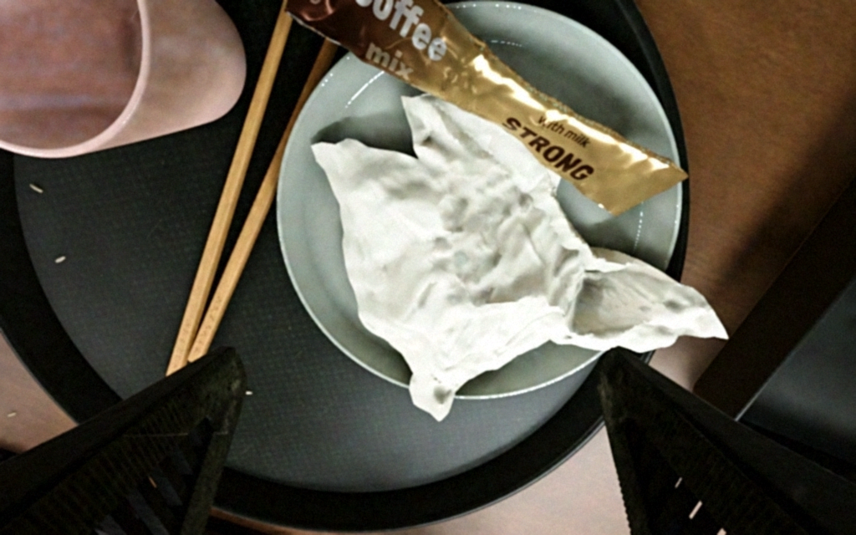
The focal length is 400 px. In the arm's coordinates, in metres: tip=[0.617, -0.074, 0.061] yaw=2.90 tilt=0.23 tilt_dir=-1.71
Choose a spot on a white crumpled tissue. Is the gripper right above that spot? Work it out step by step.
White crumpled tissue: at (466, 303)
Where the gripper would land: (424, 267)
Error right in the image ~ 0.018 m
Error up in the image ~ -0.013 m
Image right, in the arm's axes = (cos(yaw), sin(yaw)) = (cos(2.90), sin(2.90)) = (-0.971, 0.239)
Image up, in the arm's axes = (-sin(yaw), cos(yaw)) = (-0.239, -0.971)
Move = error right * image right + error up * image up = 0.018 * (-0.971, 0.239) + (-0.013) * (-0.239, -0.971) = (-0.014, 0.017) m
Goal = tip + move = (0.617, -0.074) + (-0.014, 0.017) = (0.603, -0.057) m
Distance to move = sqrt((-0.014)**2 + 0.017**2) = 0.022 m
Lined up (within 0.02 m)? 0.022 >= 0.02, so no
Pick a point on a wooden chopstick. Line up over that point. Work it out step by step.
Wooden chopstick: at (249, 136)
Where the gripper would land: (424, 267)
Error right in the image ~ -0.084 m
Error up in the image ~ 0.053 m
Image right, in the arm's axes = (cos(yaw), sin(yaw)) = (cos(2.90), sin(2.90)) = (-0.971, 0.239)
Image up, in the arm's axes = (-sin(yaw), cos(yaw)) = (-0.239, -0.971)
Move = error right * image right + error up * image up = -0.084 * (-0.971, 0.239) + 0.053 * (-0.239, -0.971) = (0.069, -0.072) m
Goal = tip + move = (0.617, -0.074) + (0.069, -0.072) = (0.686, -0.146) m
Distance to move = sqrt(0.069**2 + (-0.072)**2) = 0.100 m
Lined up before moving (within 0.02 m)? 0.100 >= 0.02, so no
